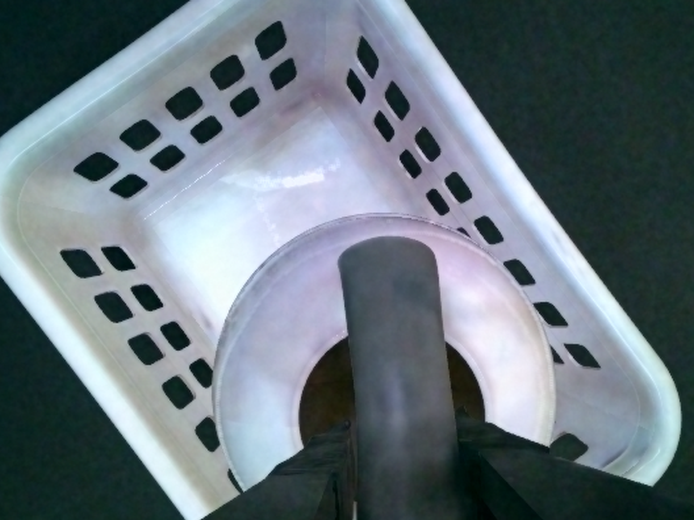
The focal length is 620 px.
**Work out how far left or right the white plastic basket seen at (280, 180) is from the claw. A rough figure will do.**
2 inches to the left

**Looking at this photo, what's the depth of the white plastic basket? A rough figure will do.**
14 inches

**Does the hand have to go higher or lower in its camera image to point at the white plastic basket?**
Up

